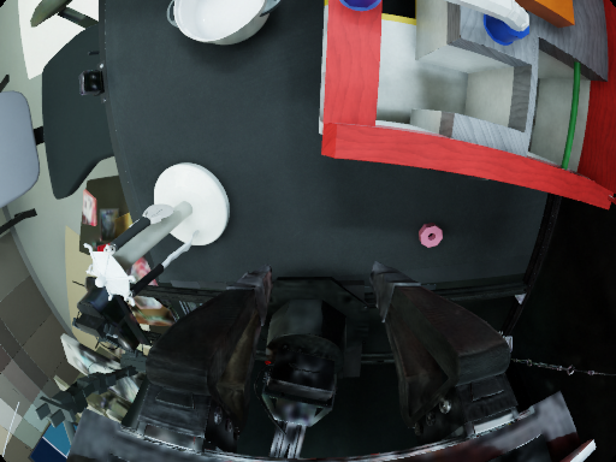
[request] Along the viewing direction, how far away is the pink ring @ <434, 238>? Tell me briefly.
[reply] About 0.356 meters.
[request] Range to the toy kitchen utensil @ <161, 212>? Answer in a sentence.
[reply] It's about 0.284 meters away.
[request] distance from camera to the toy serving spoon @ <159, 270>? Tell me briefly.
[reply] Maybe 0.278 meters.
